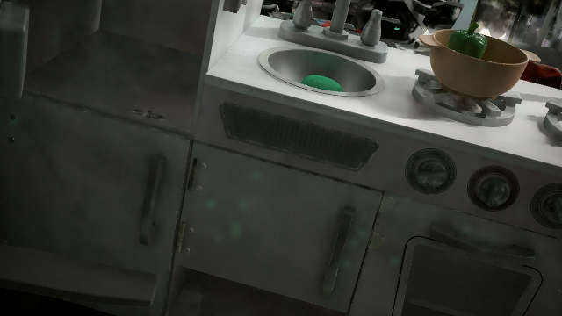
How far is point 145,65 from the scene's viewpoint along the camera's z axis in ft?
3.813

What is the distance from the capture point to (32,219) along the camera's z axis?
107.7 cm

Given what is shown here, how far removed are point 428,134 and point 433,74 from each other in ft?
0.485

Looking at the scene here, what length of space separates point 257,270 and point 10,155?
35.7 cm

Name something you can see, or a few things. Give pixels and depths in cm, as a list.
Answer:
- sink bowl (296, 60): 108.9 cm
- cabinet door (226, 207): 101.1 cm
- round container (492, 71): 93.4 cm
- oven knob (495, 196): 91.1 cm
- tap knob (367, 34): 110.8 cm

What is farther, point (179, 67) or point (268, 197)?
point (179, 67)

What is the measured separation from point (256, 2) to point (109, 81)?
0.243m

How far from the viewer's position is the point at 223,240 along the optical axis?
103.2 cm

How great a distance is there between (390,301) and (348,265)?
0.073m

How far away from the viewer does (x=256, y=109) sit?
37.38 inches

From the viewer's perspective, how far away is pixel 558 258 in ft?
3.115

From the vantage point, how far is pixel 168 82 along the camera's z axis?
1121 mm

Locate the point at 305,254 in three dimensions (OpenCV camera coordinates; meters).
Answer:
(0.031, 0.124, 1.017)

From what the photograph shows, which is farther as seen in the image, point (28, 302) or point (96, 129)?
point (28, 302)

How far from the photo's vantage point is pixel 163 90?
3.584ft

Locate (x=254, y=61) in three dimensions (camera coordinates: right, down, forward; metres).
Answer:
(-0.034, -0.122, 1.012)

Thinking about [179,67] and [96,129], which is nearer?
[96,129]

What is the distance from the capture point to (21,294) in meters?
1.171
